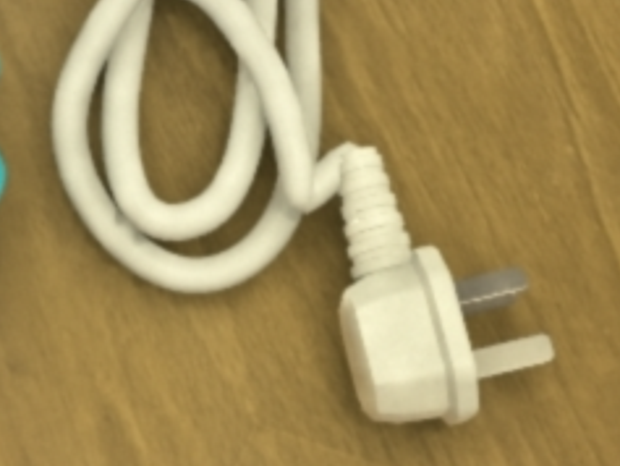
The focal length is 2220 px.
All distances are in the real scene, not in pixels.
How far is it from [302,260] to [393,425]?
0.132 ft

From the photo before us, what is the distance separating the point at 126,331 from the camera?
1.514ft

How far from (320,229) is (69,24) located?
7.0 centimetres

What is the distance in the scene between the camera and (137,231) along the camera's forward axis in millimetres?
461

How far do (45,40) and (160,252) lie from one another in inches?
2.13

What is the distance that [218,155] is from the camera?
0.478 metres

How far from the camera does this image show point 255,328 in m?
0.469

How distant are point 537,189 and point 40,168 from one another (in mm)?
112

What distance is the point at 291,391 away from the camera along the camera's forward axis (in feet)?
1.534

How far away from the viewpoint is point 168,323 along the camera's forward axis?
464 mm

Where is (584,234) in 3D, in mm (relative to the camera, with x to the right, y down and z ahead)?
(62, 0, 497)

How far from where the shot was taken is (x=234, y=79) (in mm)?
484

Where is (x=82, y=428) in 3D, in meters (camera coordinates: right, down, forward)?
(-0.046, 0.040, 0.453)

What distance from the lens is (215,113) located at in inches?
18.94

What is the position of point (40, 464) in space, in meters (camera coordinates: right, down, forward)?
(-0.054, 0.047, 0.449)

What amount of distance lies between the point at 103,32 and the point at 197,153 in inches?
1.31

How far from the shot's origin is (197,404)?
46.1 cm

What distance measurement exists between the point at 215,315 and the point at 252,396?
0.062 ft
